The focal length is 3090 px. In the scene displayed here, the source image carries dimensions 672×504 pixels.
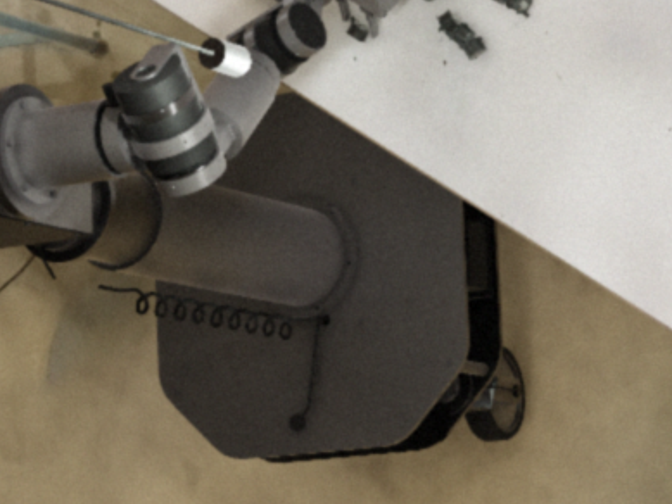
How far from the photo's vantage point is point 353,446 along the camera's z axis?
16.113 ft

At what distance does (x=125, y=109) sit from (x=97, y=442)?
1.853 metres

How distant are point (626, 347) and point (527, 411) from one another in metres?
0.207

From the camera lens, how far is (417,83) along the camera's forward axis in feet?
14.611

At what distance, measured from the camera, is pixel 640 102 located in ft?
14.032

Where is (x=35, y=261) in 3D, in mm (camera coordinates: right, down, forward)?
(-555, 17, 5723)

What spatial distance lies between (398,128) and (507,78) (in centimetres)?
18.5

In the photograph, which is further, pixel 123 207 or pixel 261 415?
pixel 261 415

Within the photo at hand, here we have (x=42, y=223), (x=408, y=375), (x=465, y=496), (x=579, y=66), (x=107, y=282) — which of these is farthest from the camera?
(x=107, y=282)

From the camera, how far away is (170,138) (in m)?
3.836

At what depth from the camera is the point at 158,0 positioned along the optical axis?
15.386 feet

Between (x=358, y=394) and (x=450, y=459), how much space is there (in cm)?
39.6

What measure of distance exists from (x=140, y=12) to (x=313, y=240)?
966mm

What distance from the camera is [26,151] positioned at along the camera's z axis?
3.930 metres

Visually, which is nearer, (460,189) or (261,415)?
(460,189)

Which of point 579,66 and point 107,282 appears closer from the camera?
point 579,66

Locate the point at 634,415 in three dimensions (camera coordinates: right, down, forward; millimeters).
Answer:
(493, 270, 5099)

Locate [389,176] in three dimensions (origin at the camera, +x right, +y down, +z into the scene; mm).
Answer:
(85, -120, 4934)

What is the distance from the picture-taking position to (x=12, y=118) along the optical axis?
12.944 ft

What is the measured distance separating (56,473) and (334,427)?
88.6 centimetres

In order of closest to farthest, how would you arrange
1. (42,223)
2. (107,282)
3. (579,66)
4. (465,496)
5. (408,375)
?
(42,223) → (579,66) → (408,375) → (465,496) → (107,282)

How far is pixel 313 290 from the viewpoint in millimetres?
4913

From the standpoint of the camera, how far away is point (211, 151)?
3.873 metres
